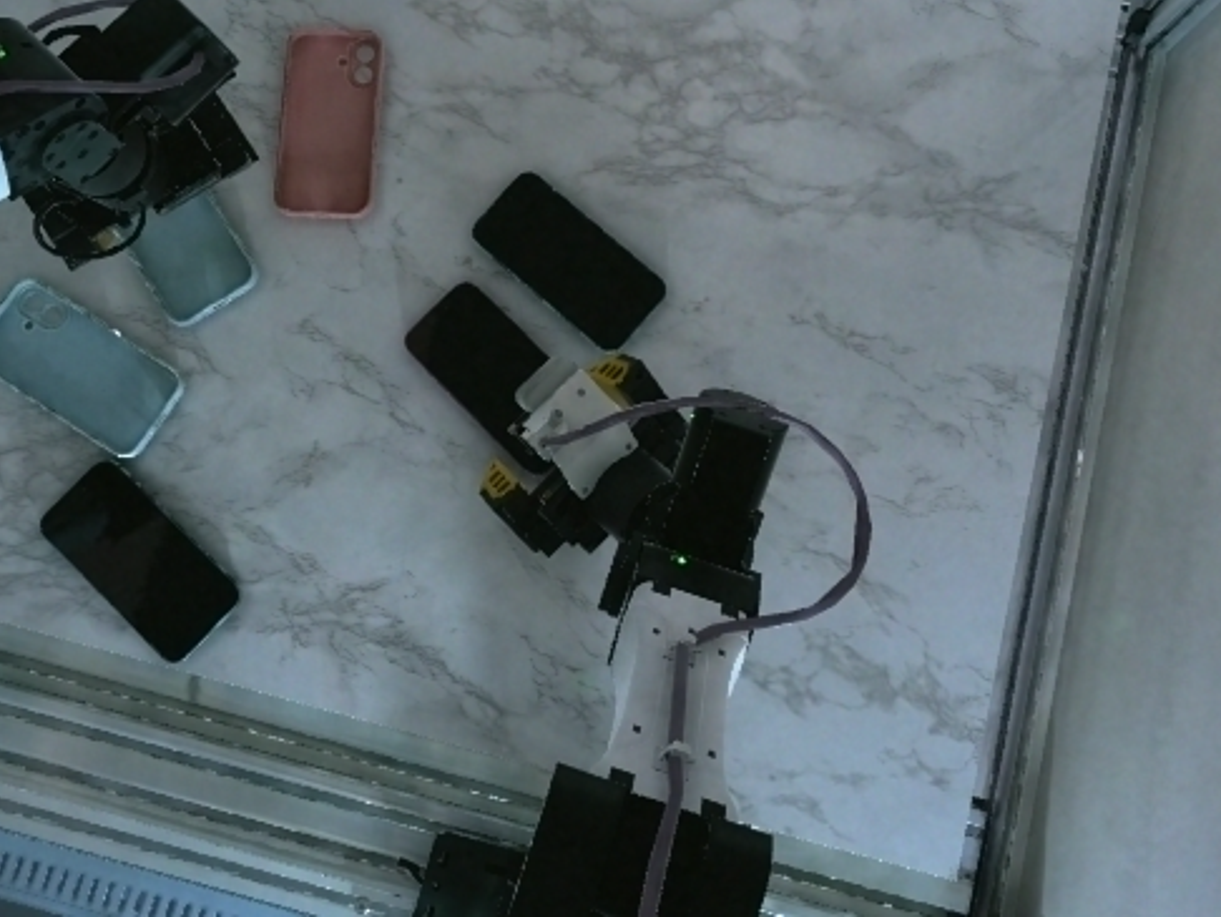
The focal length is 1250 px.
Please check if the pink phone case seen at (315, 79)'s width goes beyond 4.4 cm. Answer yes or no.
Yes
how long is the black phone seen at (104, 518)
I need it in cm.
Approximately 14.8 cm.
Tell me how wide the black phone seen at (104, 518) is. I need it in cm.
Probably around 7.3 cm.
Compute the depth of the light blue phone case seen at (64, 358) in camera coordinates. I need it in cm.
I'd say 92.8 cm.
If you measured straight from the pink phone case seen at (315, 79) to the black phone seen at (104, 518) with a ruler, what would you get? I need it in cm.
About 36.5 cm apart.
